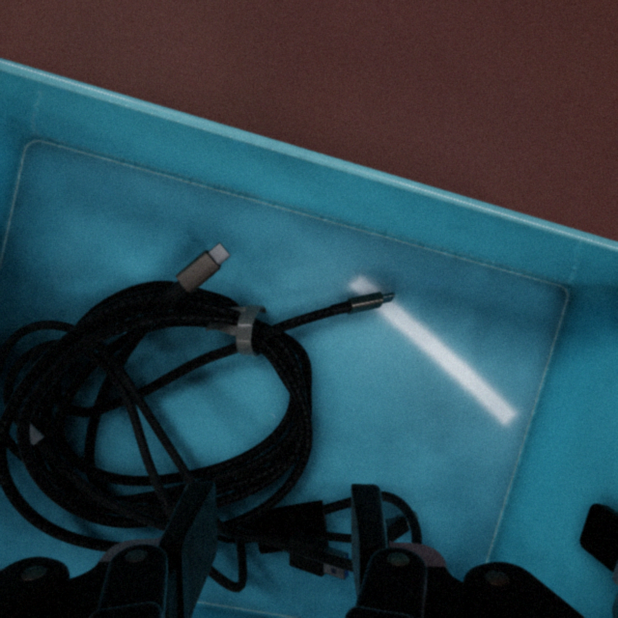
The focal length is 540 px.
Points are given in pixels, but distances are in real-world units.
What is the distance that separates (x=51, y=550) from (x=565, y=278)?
30.2 cm

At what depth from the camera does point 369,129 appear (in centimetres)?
27.8

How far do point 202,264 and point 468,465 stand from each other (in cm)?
18.7

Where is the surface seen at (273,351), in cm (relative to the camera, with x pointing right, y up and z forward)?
(-1.8, -2.1, 26.8)

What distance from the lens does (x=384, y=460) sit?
0.295 m

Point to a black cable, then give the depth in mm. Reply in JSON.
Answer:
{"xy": [289, 531], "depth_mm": 280}

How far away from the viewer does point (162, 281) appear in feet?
0.874

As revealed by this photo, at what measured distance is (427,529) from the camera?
30.4 cm

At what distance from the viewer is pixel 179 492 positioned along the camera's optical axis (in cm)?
27.3

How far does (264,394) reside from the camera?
282 millimetres

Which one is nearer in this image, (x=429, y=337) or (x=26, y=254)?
(x=26, y=254)

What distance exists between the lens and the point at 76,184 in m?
0.260

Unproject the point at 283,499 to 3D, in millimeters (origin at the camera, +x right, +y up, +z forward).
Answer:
(-14, -103, 290)

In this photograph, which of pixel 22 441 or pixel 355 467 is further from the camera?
pixel 355 467

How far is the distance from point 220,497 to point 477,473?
144mm

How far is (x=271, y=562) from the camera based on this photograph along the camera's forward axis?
0.295m

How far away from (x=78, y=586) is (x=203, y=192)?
7.68 inches

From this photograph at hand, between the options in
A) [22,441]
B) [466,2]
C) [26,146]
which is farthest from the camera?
[466,2]
